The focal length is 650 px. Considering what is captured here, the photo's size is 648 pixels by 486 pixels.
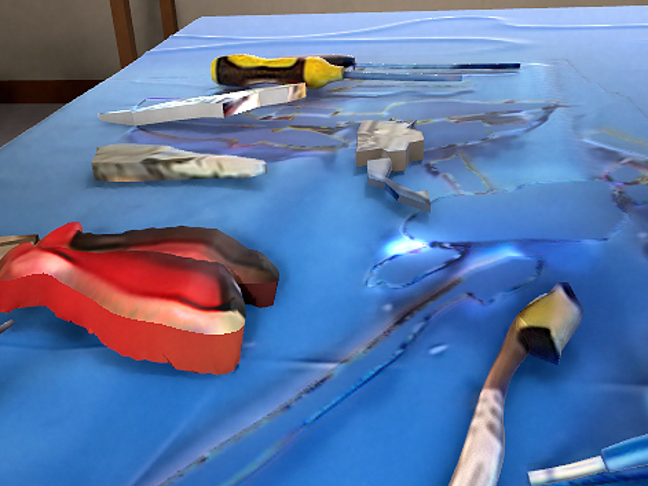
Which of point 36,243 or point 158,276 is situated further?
point 36,243

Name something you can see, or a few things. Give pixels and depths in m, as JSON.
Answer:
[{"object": "tapered metal scrap", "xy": [226, 167], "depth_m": 0.362}, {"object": "red handled pliers", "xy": [152, 317], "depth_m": 0.221}]

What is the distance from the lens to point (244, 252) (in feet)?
0.880

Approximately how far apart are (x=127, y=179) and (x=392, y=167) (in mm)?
152

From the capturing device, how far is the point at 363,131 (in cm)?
41.5

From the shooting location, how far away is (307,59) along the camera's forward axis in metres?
0.523

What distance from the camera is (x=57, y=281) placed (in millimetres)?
241

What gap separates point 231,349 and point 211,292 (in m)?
0.029

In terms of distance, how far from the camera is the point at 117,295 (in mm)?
229

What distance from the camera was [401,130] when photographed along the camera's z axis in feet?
1.336

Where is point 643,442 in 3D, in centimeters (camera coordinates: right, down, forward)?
(7.8, 4.9, 16.2)

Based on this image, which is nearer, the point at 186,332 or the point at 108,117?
the point at 186,332

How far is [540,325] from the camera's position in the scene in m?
0.211

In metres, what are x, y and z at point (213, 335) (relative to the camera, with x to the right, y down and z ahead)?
(-0.037, 0.031, 0.216)

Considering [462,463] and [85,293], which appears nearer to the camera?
[462,463]

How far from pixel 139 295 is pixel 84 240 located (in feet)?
0.199

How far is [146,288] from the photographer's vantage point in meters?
0.234

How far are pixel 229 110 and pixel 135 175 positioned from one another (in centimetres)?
10.5
